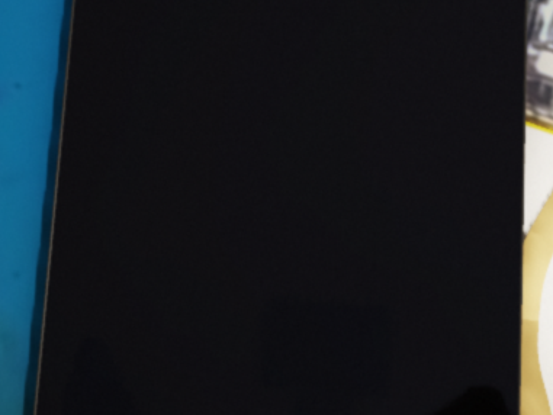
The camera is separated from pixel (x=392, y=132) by 15.1 centimeters.
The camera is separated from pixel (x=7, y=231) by 15.6 centimeters.
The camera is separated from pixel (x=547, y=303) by 15.3 centimeters.
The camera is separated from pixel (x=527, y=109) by 16.0 centimeters.
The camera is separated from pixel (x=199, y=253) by 15.0 centimeters.
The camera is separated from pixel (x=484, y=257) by 14.8 centimeters.
